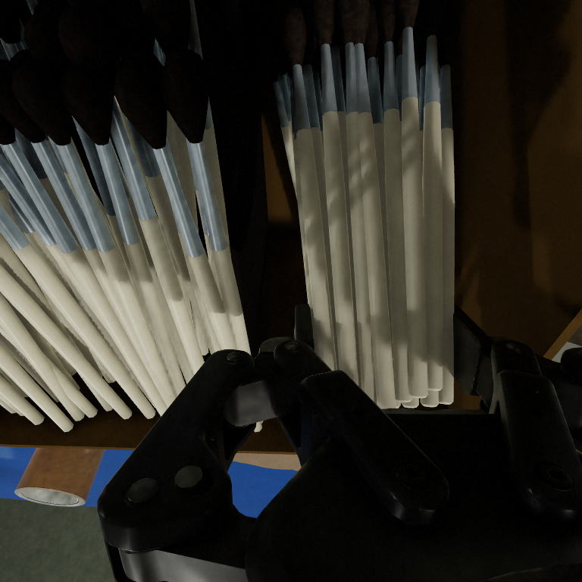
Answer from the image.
The Euclidean distance from the surface at (130, 126) to the surface at (8, 474) measures 46.4 in.
The distance from the camera to the surface at (341, 402) comes out to 3.4 in.
Seen from the camera, the surface at (342, 177) lies at a depth of 5.6 in.
Between the surface at (121, 67) and the surface at (250, 550), the nearer to the camera turns out to be the surface at (250, 550).
Between the surface at (8, 474) and the surface at (130, 126), the one that comes first in depth is the surface at (130, 126).
The depth of the surface at (553, 332) is 5.4 in.
